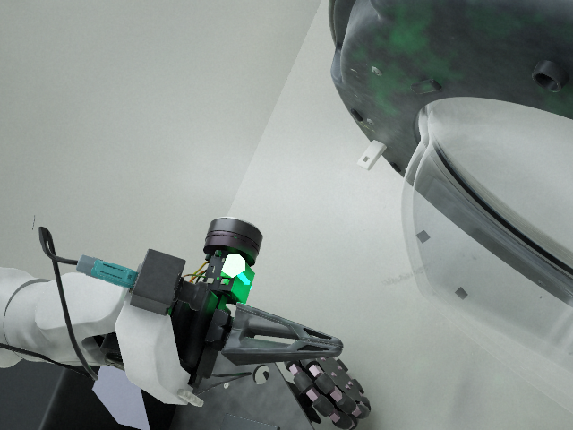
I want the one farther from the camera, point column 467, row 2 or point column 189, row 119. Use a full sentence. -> Between point column 467, row 2 and point column 189, row 119, the object deeper in the scene is point column 189, row 119.
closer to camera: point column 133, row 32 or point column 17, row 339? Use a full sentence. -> Measured from the camera, the closer of point column 133, row 32 and point column 17, row 339 is point column 17, row 339.
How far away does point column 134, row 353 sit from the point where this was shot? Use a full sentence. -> In camera coordinates, point column 134, row 353 has a depth of 40 centimetres.
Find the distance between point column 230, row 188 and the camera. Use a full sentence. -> The distance from the camera to point column 230, row 188 is 131 centimetres.
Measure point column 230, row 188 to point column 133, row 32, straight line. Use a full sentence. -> The 3D distance between point column 230, row 188 and point column 133, row 32 comes to 73 centimetres.
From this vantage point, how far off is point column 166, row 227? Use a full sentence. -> By my estimate, point column 166, row 227 is 136 centimetres from the camera.
